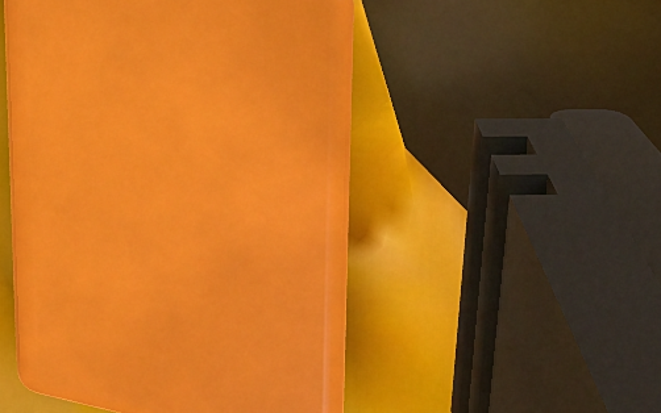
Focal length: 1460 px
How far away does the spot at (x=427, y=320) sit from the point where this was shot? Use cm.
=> 9.9 centimeters.
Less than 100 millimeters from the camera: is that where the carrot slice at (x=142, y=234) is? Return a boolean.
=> True
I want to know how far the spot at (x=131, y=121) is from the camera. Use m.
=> 0.078 meters.
